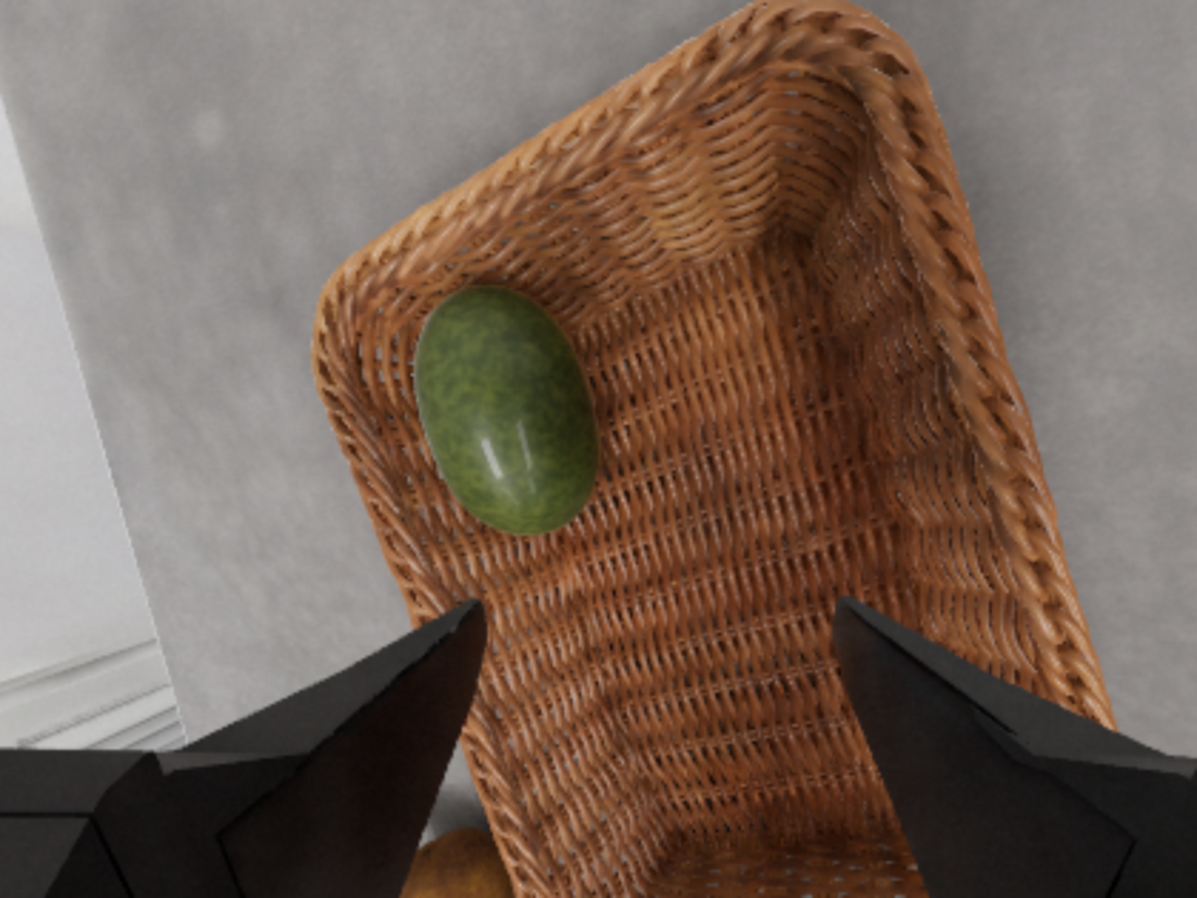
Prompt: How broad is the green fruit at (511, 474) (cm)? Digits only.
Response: 5.4

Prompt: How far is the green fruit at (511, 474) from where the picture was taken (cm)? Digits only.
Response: 18.3

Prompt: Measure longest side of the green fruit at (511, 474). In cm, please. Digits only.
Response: 8.2

